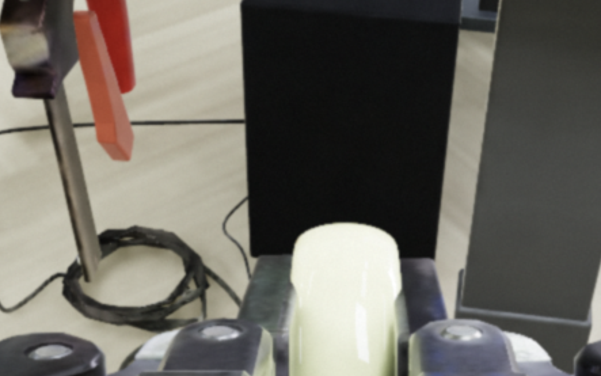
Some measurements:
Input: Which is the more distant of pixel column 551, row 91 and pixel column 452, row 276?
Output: pixel column 452, row 276
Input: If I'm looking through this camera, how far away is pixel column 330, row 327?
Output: 0.15 m
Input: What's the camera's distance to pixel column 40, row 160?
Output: 1.55 m
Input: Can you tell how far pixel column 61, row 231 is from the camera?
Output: 1.45 m
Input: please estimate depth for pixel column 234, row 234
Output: 1.44 m
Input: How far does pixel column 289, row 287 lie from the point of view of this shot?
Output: 0.16 m
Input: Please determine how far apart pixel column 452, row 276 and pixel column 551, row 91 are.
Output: 0.81 m
